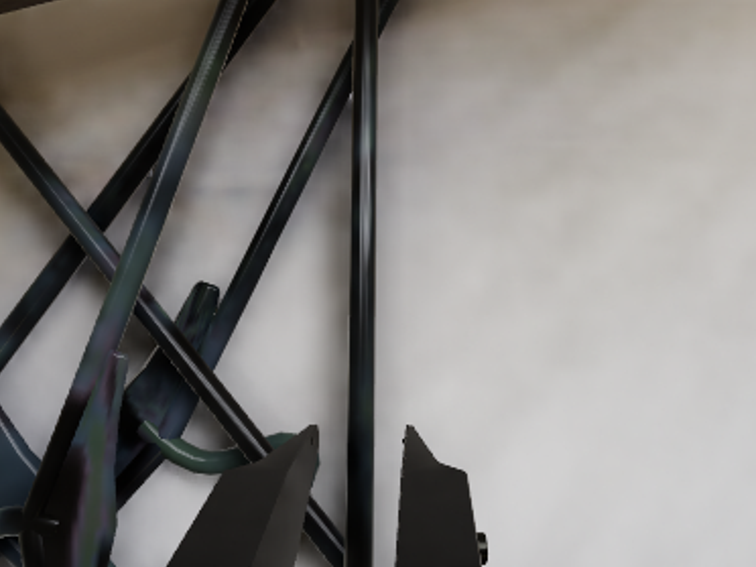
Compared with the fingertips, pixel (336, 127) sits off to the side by 0.5 in left.
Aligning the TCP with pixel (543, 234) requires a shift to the right.
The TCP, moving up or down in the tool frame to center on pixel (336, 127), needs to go 3.1 in up.
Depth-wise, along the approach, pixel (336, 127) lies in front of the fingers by 2.4 in.
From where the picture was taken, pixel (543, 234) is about 6.2 in away.
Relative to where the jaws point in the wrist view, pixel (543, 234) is 1.8 in up.
